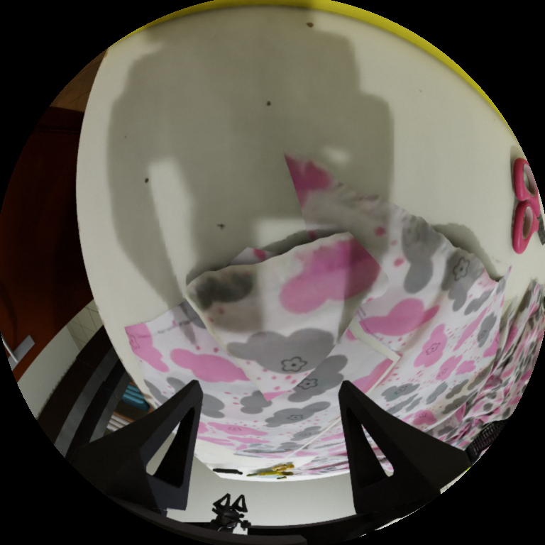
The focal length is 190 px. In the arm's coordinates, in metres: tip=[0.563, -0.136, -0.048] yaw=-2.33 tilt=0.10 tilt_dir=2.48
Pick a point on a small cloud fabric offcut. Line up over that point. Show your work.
Small cloud fabric offcut: at (296, 318)
Where the gripper would land: (270, 369)
Offset right in the image ≈ 0.012 m
Offset up in the image ≈ 0.040 m
Image right, in the arm's axes = (cos(yaw), sin(yaw)) = (cos(-2.33), sin(-2.33)) = (-0.688, -0.725)
Image up, in the arm's axes = (-sin(yaw), cos(yaw)) = (0.725, -0.688)
Move = offset right · image right + offset up · image up = 0.012 · (-0.688, -0.725) + 0.040 · (0.725, -0.688) = (0.021, -0.036) m
Target = tip + move = (0.563, -0.136) + (0.021, -0.036) = (0.584, -0.172) m
Length of the move = √(0.021² + (-0.036)²) = 0.042 m
Lined up before moving (within 0.02 m)? 0.042 ≥ 0.02, so no
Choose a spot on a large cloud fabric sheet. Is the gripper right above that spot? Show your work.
Large cloud fabric sheet: at (477, 339)
Where the gripper would land: (270, 369)
Offset right in the image ≈ 0.240 m
Offset up in the image ≈ -0.023 m, ignoring height (the point only appears above the landing spot because of the viewpoint)
Image right, in the arm's axes = (cos(yaw), sin(yaw)) = (cos(-2.33), sin(-2.33)) = (-0.688, -0.725)
Image up, in the arm's axes = (-sin(yaw), cos(yaw)) = (0.725, -0.688)
Move = offset right · image right + offset up · image up = 0.240 · (-0.688, -0.725) + (-0.023) · (0.725, -0.688) = (-0.182, -0.158) m
Target = tip + move = (0.563, -0.136) + (-0.182, -0.158) = (0.381, -0.294) m
Length of the move = √((-0.182)² + (-0.158)²) = 0.241 m
Lined up (within 0.02 m)? 0.241 ≥ 0.02, so no
